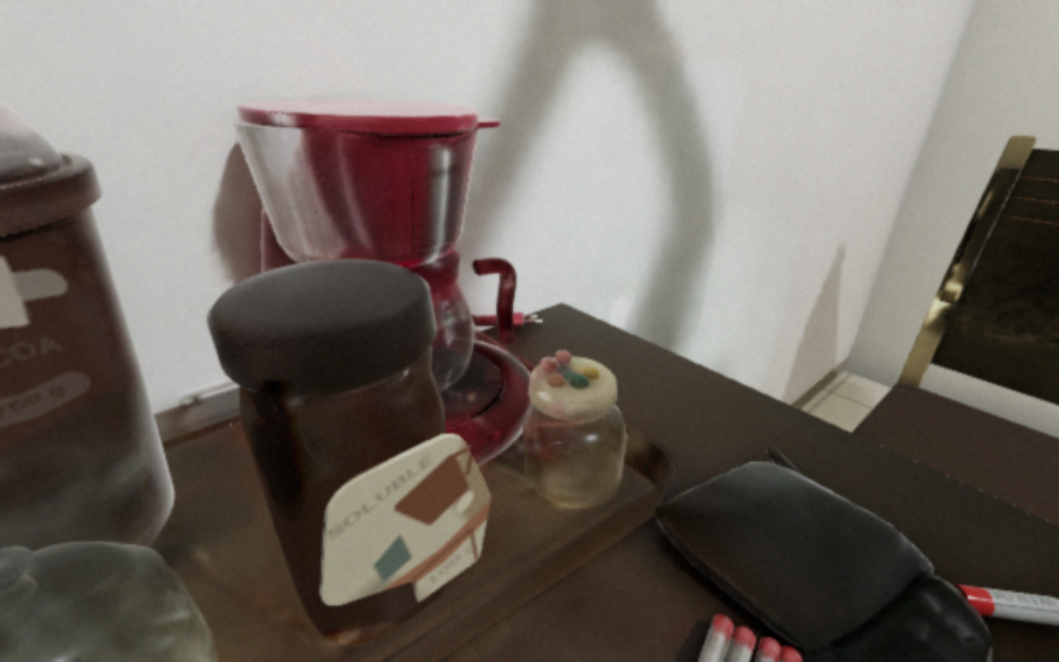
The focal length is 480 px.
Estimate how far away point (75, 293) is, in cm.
23.0
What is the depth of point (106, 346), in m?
0.251
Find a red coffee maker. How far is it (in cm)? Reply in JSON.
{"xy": [349, 176], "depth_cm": 29.3}
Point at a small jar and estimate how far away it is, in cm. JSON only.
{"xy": [594, 450], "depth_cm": 30.7}
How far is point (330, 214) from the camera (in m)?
0.307
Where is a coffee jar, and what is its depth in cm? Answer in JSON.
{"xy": [349, 500], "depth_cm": 19.6}
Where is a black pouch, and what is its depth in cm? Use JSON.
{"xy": [877, 590], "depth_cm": 25.7}
